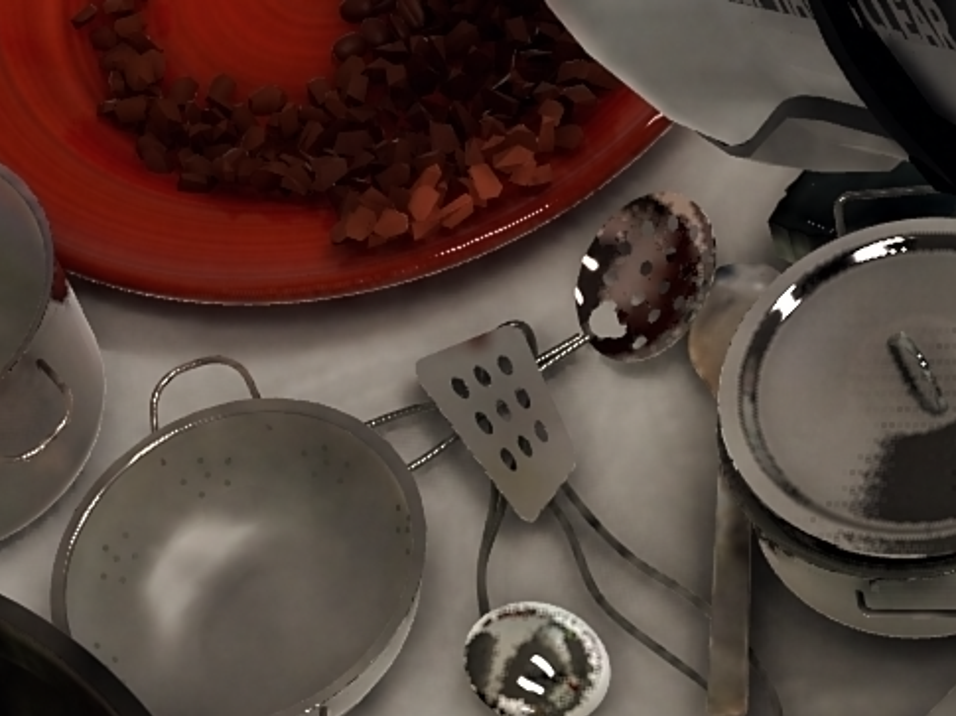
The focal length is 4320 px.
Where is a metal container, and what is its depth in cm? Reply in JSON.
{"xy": [308, 551], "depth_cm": 110.1}
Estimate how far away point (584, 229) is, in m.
1.146
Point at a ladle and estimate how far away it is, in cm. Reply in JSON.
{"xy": [560, 659], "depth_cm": 106.1}
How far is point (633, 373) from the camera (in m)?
1.118
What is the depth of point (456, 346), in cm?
112.4
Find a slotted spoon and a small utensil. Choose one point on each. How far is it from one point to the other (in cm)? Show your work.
Slotted spoon: at (673, 318), depth ≈ 111.7 cm
Small utensil: at (446, 365), depth ≈ 112.1 cm
Offset in the image plane ≈ 6.0 cm
Depth offset = 112.1 − 111.7 = 0.4 cm
Total distance = √(offset in the image plane² + depth offset²) = √(6.0² + 0.4²) = 6.0 cm
